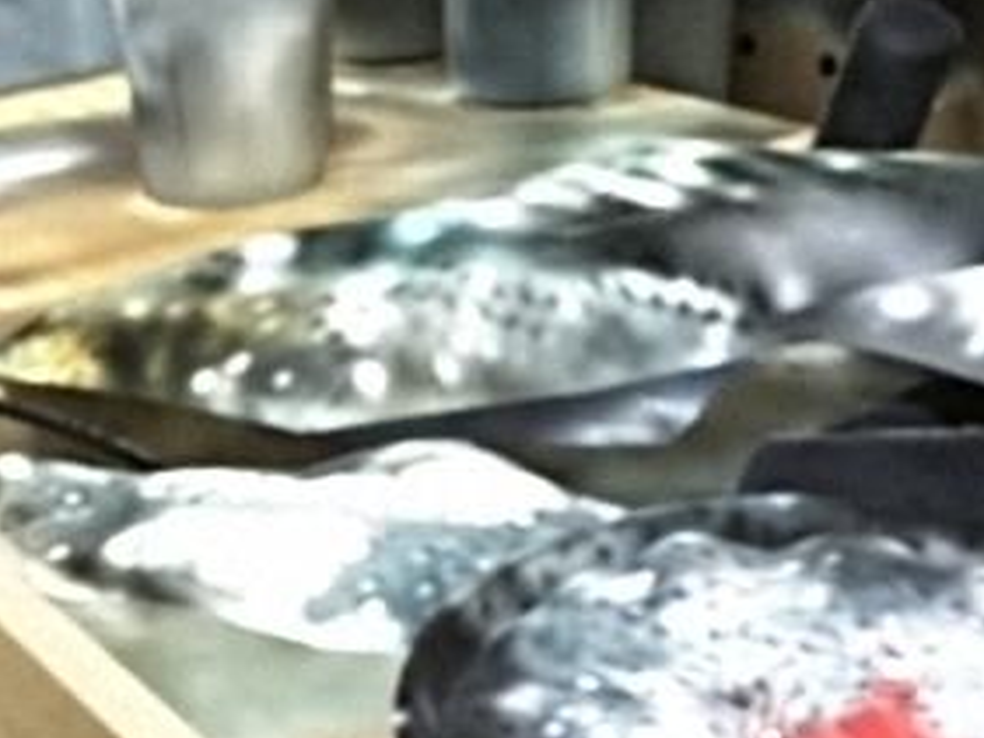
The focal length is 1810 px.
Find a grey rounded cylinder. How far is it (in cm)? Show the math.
Location: (218, 71)
Edge pixels: (119, 43), (332, 43)
Size in the image = 332 − 119 = 213 px
True size ≈ 4.2 cm
Depth = focal length × true size / size in the image = 1810 × 4.2 / 213 = 35.7 cm
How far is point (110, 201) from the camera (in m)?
0.361
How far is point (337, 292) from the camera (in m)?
0.233
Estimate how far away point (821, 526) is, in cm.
19.5
